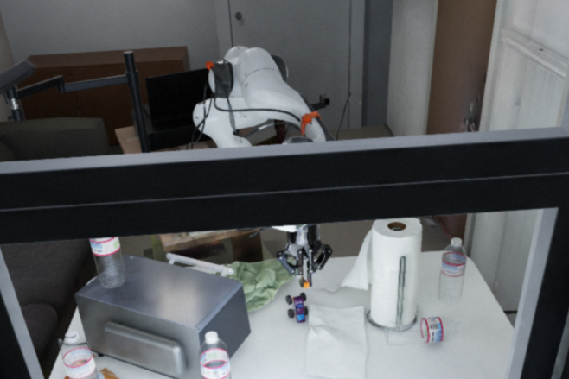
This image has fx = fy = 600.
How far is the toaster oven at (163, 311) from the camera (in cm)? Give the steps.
Real span: about 41.8 cm
Endpoints: (85, 285), (245, 339)
Apparent span = sqrt((245 - 85)^2 + (339 - 285)^2) = 169 px
Distance = focal length * real span / apparent span = 600 * 41.8 / 169 = 148.4 cm
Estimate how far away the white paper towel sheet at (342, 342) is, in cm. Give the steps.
Real span: about 15.4 cm
Endpoints: (307, 340), (366, 344)
Apparent span = sqrt((366 - 307)^2 + (344 - 340)^2) = 59 px
Distance = focal length * real span / apparent span = 600 * 15.4 / 59 = 156.6 cm
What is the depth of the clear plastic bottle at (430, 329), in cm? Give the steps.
Real span: about 19.6 cm
Endpoints: (384, 334), (461, 327)
Apparent span = sqrt((461 - 384)^2 + (334 - 327)^2) = 77 px
Distance = focal length * real span / apparent span = 600 * 19.6 / 77 = 152.7 cm
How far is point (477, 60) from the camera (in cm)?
284.2
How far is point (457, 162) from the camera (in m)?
0.679
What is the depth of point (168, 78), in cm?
260.5
